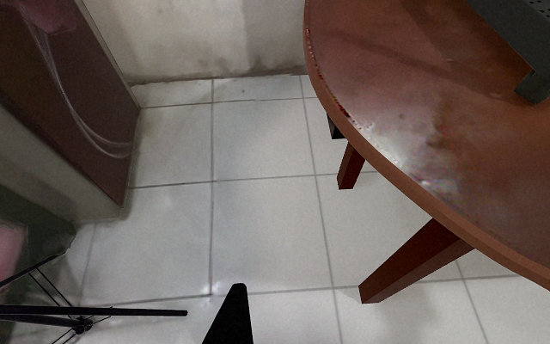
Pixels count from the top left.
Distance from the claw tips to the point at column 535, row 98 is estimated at 31cm.
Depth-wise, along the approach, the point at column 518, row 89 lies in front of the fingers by 20cm.
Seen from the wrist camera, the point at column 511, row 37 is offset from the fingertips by 23cm right.
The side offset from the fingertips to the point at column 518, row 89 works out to 24cm right.
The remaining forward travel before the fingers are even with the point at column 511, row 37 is 22cm.
